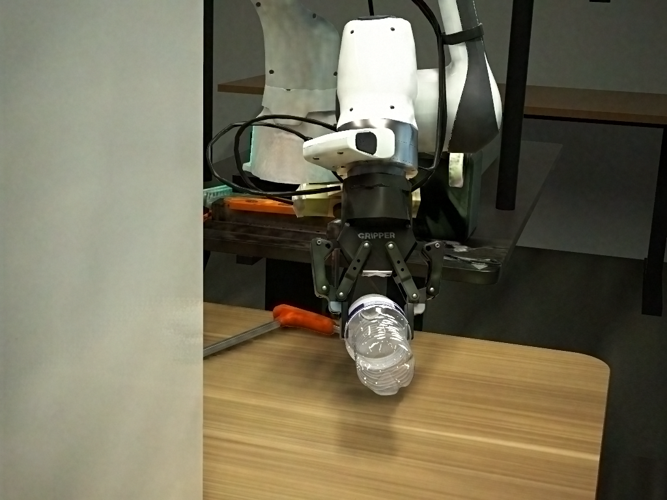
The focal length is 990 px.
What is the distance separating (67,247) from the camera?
22.18 inches

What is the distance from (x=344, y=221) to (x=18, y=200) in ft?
1.811

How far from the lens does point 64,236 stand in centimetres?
55.9

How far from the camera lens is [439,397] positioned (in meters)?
1.062

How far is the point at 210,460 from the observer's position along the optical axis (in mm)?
905

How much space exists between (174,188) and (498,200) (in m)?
1.000

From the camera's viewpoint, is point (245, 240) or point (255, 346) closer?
point (255, 346)

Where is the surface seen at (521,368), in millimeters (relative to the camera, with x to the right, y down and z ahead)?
(218, 138, 1151)

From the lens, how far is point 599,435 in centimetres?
98.5

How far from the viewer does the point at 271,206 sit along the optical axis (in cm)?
139.1

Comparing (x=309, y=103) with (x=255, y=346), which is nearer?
(x=255, y=346)

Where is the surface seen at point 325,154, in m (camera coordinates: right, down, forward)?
(-0.008, -0.096, 1.000)

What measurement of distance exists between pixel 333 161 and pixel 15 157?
0.541 meters

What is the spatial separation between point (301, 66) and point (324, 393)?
0.557 meters

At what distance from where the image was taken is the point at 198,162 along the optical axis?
0.718 m

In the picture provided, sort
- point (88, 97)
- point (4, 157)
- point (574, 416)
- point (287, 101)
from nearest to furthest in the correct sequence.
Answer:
point (4, 157), point (88, 97), point (574, 416), point (287, 101)

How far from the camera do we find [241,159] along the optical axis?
1.956 m

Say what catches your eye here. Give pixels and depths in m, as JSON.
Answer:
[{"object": "large hex key", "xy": [301, 321], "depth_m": 1.247}, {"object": "clear plastic water bottle", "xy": [389, 367], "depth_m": 0.915}]
